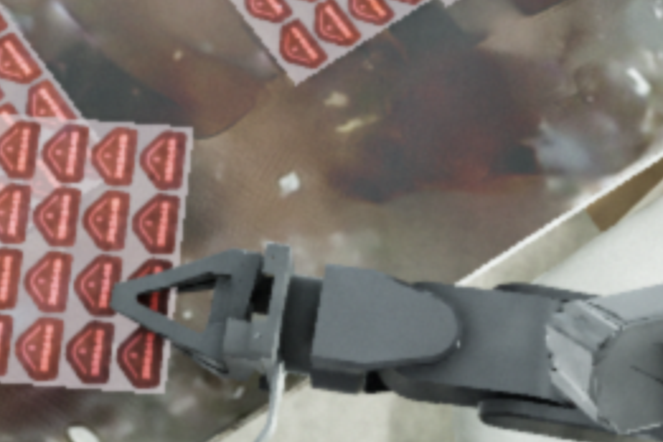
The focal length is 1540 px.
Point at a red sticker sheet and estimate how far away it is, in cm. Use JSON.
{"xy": [80, 179], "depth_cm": 91.1}
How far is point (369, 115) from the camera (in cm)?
103.8
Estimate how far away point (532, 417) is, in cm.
85.1
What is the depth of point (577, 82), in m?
1.07
